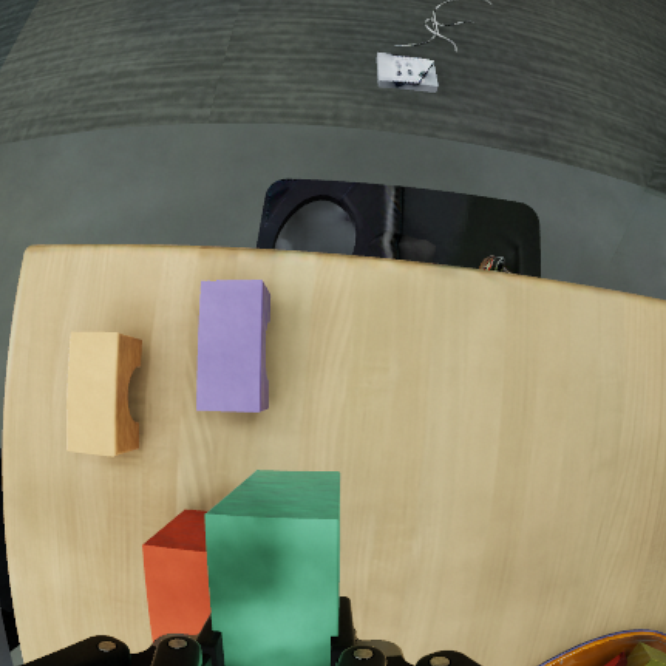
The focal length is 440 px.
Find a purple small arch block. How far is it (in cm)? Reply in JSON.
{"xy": [232, 376], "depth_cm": 24.0}
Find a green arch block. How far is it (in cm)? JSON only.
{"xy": [292, 566], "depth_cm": 10.8}
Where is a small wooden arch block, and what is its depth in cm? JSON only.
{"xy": [104, 430], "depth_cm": 23.6}
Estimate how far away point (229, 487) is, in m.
0.271
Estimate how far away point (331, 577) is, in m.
0.107
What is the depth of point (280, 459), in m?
0.273
